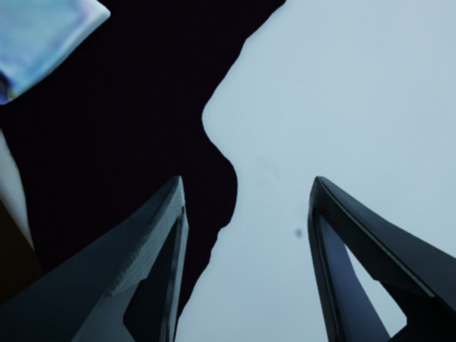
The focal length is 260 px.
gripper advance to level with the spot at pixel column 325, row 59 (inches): 6
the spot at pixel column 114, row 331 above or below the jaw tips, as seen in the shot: below
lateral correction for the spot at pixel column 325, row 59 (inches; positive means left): -3
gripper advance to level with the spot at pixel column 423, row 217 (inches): 3
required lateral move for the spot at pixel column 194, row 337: left
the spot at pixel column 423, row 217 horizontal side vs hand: right
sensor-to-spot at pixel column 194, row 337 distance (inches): 10
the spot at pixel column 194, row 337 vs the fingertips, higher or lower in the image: lower
